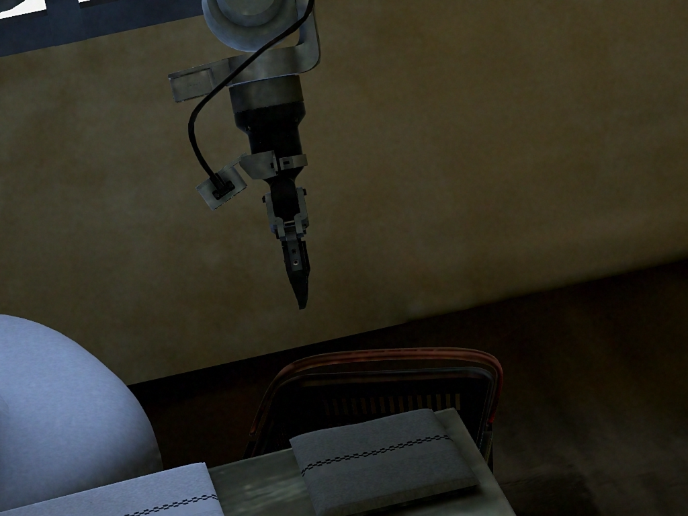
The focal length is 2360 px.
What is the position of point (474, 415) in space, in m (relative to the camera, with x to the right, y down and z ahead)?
(0.149, 0.180, 2.696)

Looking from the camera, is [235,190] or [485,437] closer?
[235,190]

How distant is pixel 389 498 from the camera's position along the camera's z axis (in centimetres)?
206.1

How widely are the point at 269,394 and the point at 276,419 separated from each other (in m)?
0.040

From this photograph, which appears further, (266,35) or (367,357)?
(367,357)

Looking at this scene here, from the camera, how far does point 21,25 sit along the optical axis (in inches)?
112.75

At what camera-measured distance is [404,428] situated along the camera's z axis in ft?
7.078

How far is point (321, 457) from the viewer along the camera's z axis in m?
2.134

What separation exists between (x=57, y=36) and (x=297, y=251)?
76.7 centimetres

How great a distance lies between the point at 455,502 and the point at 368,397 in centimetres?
65.7

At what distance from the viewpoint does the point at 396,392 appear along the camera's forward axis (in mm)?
2704

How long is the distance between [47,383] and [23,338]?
0.415ft

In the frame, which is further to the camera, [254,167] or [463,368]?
[463,368]

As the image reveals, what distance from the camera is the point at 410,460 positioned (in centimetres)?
210.6

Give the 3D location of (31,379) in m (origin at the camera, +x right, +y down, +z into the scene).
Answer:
(-0.345, 0.134, 2.600)

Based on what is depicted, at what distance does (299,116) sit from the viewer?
225.9 cm

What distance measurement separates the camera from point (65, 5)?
2861 mm
